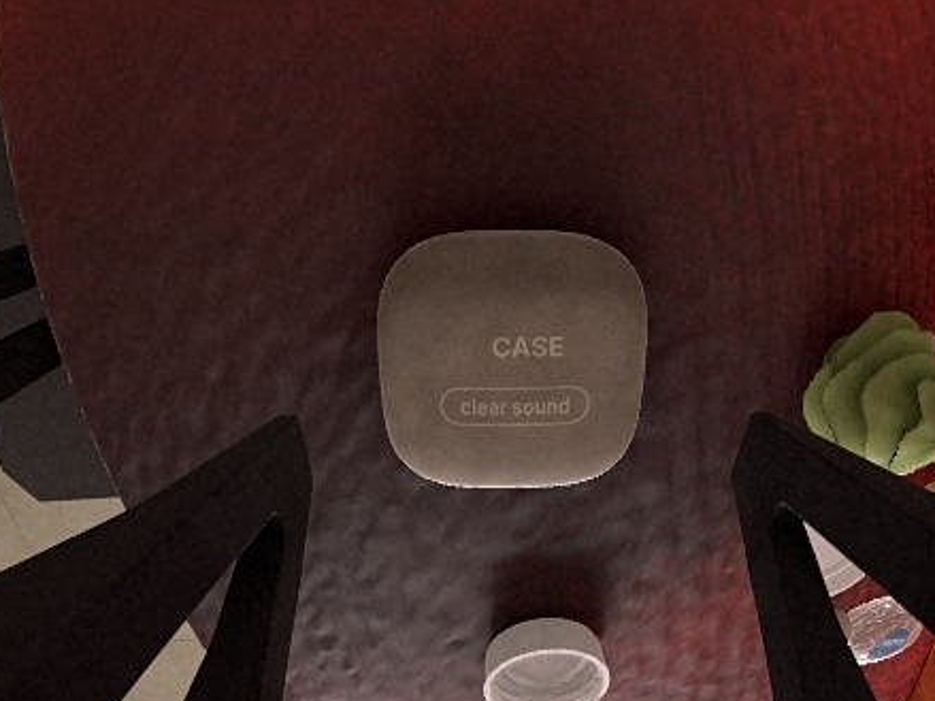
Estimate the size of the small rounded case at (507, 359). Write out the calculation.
Real span ≈ 4.8 cm
Edges: (379, 359), (645, 359)
Apparent span = 645 - 379 = 266 px
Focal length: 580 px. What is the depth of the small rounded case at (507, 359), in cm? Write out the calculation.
Distance from the camera = focal length · real span / apparent span = 580 · 4.8 / 266 = 10.5 cm
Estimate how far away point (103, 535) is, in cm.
4.2
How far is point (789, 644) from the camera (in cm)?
6.3
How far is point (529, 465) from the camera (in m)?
0.10
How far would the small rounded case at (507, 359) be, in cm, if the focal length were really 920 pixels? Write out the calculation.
Distance from the camera = focal length · real span / apparent span = 920 · 4.8 / 266 = 16.6 cm
